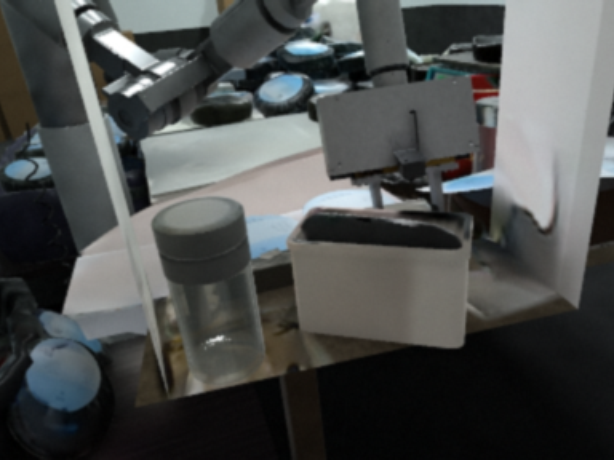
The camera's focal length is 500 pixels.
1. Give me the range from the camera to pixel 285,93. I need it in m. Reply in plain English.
Looks like 1.63 m.
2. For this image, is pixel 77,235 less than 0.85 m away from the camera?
No.
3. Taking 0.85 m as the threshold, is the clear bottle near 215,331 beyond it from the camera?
No.
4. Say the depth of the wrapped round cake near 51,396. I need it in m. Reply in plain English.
It's about 0.93 m away.
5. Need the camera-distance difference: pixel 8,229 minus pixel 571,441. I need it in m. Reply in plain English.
It's 0.35 m farther away.
